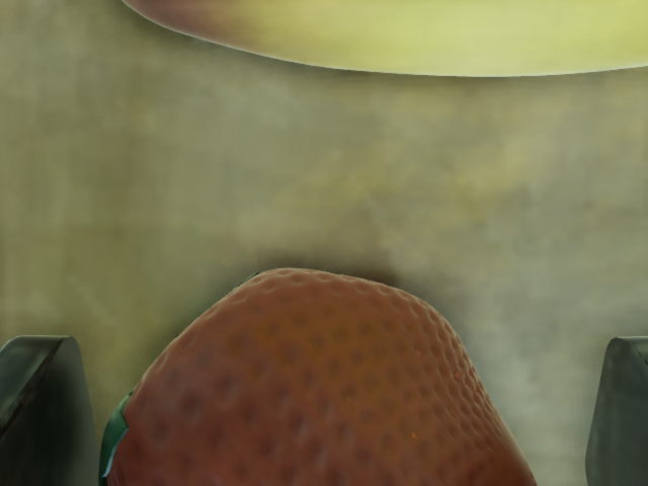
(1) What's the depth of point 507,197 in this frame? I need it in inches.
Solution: 3.3
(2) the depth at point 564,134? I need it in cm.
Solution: 8.0
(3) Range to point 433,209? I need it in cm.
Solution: 8.3
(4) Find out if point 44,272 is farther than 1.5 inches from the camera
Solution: yes
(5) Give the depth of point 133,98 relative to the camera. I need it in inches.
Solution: 3.1
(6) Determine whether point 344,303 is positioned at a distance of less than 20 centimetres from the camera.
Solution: yes
